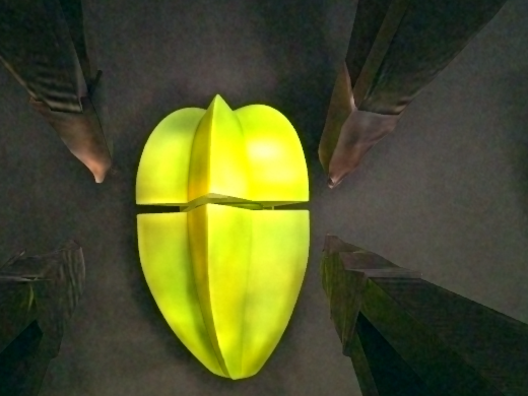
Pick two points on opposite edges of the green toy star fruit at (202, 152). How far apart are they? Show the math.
True span ~ 4.6 cm
Edge pixels: (142, 154), (302, 150)
Span in the image = sqrt((302 - 142)**2 + (154 - 150)**2) = 160 px
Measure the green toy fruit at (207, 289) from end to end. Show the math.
True span ~ 4.3 cm
Edge pixels: (148, 286), (297, 296)
Span in the image = sqrt((297 - 148)**2 + (296 - 286)**2) = 149 px
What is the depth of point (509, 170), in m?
0.158
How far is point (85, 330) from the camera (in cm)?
15.3
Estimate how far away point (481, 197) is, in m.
0.157
